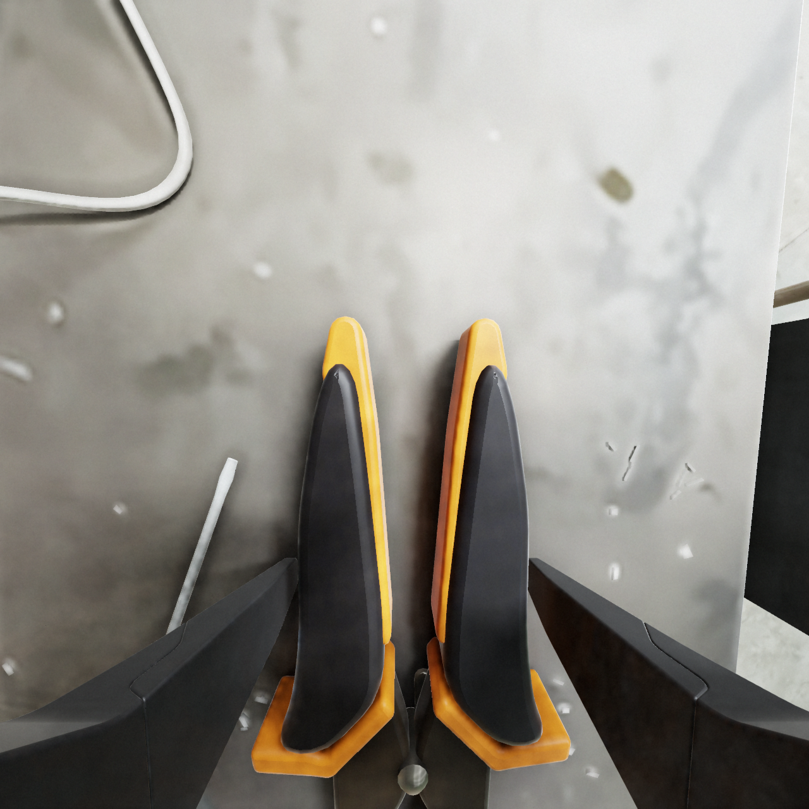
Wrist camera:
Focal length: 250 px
State the lateral offset of the point at <772, 91> with respect to the gripper tips. Give it in inches. Answer in JSON. Use signs: + is right. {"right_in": 5.3}
What is the separation between the fingertips and the point at <763, 160>? Give it in inches. Answer in JSON. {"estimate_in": 8.0}
How far must you still advance to be level with the point at <694, 285>? Give it in inches. Answer in JSON. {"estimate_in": 0.4}
You're looking through the wrist camera. How would you move to aim straight at the point at <694, 285>? Give it in inches. Answer in JSON. Count right and down as positive. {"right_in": 4.3, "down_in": -4.3}
Give me the depth of the point at <772, 91>. Give it in inches. Answer in JSON. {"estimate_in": 3.7}
